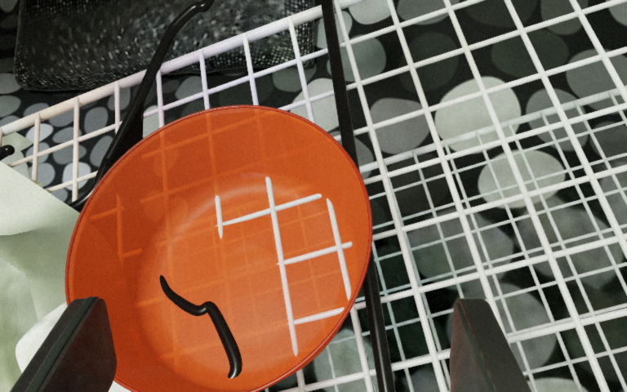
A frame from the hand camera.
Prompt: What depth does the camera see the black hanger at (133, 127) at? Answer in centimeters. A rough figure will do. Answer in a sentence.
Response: The black hanger at (133, 127) lies at roughly 29 centimeters from the camera.

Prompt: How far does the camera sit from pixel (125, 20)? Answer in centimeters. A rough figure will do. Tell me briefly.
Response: From the lens, pixel (125, 20) is about 72 centimeters away.

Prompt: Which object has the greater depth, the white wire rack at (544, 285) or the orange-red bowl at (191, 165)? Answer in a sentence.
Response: Of the two, the white wire rack at (544, 285) and the orange-red bowl at (191, 165), the farther is the white wire rack.

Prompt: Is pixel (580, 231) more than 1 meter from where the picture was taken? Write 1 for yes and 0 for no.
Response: 0

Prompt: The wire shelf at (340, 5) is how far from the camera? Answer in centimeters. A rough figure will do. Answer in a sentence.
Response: Along the camera's viewing axis, the wire shelf at (340, 5) is 29 centimeters out.

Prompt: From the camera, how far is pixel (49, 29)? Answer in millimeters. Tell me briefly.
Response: Looking through the camera, pixel (49, 29) is about 754 millimeters away.

